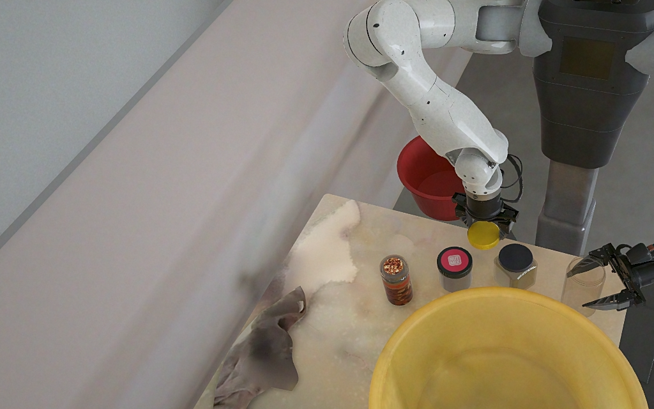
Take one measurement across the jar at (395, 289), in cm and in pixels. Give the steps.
Actual size: about 6.2 cm
Edge pixels: (385, 292), (411, 286)
Size in the image = sqrt((411 - 385)^2 + (292 - 286)^2) = 27 px
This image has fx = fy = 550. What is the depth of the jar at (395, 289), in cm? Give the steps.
Depth = focal length * actual size / size in the image = 550 * 6.2 / 27 = 126.3 cm
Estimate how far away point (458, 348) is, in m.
1.20
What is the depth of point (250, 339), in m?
1.32
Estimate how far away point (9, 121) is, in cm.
84.9
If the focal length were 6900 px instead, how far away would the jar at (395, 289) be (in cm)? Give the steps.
Depth = focal length * actual size / size in the image = 6900 * 6.2 / 27 = 1584.4 cm
